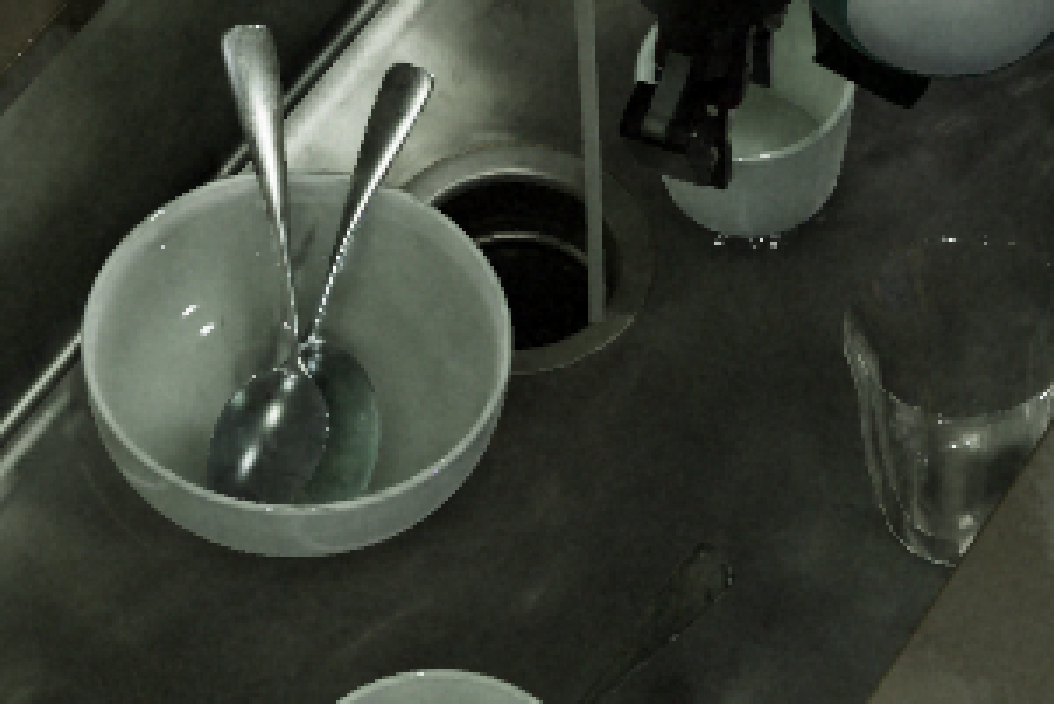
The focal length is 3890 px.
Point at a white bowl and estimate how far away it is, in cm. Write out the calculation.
Position in the image: (379, 397)
Edges: (80, 362), (511, 362)
Span in the image = 511 − 80 = 431 px
Physical span ≈ 16.5 cm
Distance = focal length × physical span ÷ span in the image = 3890 × 16.5 ÷ 431 = 148.9 cm
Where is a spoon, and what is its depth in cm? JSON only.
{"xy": [404, 78], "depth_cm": 154.0}
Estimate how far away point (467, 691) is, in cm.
138.6
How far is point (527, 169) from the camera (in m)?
1.630
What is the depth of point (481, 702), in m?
1.389
